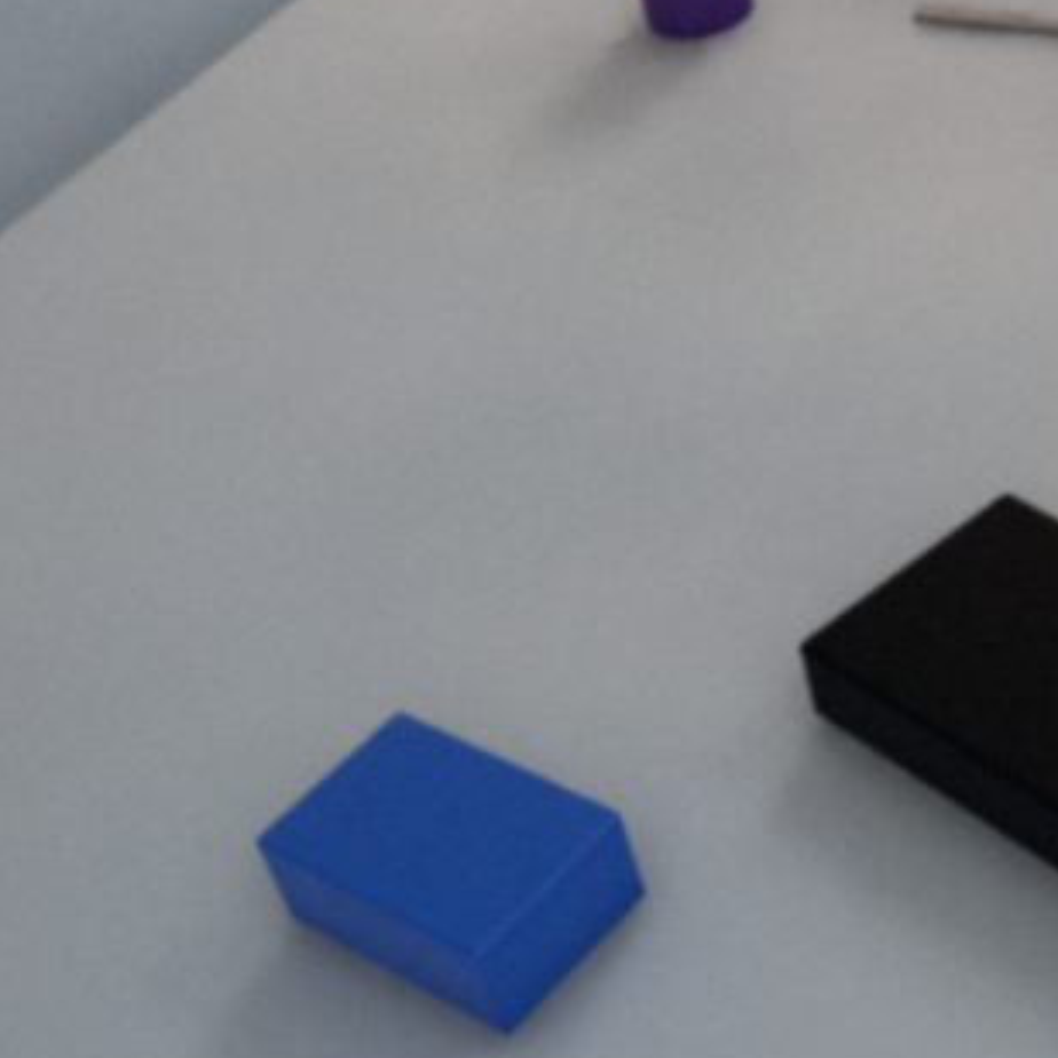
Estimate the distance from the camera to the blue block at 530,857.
It's roughly 662 millimetres from the lens.
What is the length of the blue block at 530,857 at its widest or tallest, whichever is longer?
96 millimetres or so.
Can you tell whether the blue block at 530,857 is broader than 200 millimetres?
No.
